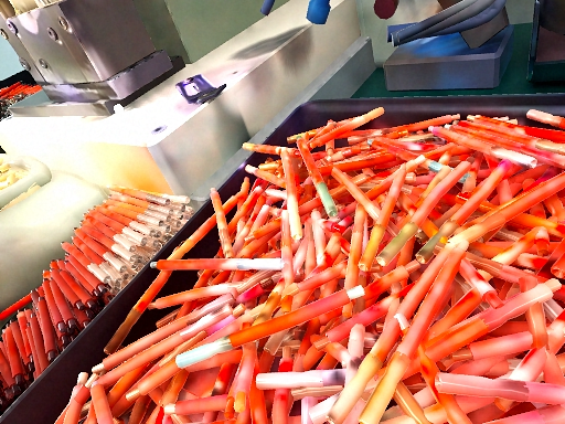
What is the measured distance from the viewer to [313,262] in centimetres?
15.5

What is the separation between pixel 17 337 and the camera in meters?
0.210

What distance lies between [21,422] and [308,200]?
14.3 centimetres

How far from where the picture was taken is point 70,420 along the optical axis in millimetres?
129

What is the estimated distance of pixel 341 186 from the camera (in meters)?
0.171

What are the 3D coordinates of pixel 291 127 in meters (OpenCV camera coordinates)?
(0.007, -0.059, 0.267)

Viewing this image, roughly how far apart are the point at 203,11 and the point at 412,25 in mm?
171

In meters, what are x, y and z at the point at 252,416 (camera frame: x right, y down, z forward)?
(-0.009, 0.058, 0.108)

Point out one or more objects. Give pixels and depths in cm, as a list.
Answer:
- orange-red rod (315, 307): 11.7 cm
- thin tubes (537, 359): 9.3 cm

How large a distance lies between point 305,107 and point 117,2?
0.144 meters

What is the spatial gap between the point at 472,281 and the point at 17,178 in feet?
1.070

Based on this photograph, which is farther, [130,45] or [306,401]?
[130,45]

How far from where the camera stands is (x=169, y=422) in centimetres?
12.7

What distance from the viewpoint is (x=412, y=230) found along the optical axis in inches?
5.22

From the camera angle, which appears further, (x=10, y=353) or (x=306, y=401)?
(x=10, y=353)

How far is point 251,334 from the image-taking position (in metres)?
0.119

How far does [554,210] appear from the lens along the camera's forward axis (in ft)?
0.428

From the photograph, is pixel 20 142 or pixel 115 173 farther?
pixel 20 142
